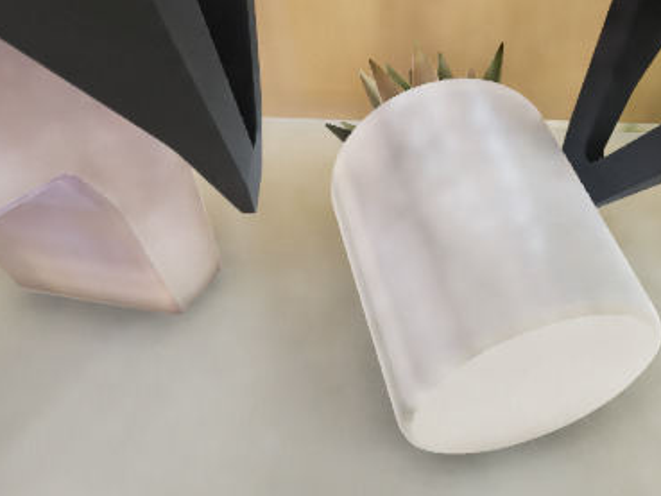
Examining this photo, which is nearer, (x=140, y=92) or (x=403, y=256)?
(x=140, y=92)

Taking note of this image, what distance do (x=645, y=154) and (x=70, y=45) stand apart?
0.094 metres

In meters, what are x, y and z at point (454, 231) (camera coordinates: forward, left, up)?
(0.066, -0.021, 0.003)

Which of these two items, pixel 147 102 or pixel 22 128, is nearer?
pixel 147 102

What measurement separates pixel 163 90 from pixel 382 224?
4.2 centimetres

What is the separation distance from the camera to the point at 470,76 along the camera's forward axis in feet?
0.342

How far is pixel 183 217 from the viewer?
0.392ft

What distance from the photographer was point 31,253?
0.407 ft

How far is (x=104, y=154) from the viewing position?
9.4cm

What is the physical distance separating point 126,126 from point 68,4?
6.3cm

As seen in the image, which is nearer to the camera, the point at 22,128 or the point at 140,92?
the point at 140,92

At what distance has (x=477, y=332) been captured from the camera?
0.190 ft

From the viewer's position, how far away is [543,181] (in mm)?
68

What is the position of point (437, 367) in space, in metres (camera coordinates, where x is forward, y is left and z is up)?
(0.061, -0.016, -0.016)

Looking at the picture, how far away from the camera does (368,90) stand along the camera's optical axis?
0.415 feet

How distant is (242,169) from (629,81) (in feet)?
0.290

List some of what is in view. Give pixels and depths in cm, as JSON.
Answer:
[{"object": "small potted succulent", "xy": [516, 262], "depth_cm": 5.9}]

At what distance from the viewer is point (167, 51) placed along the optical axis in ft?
0.139
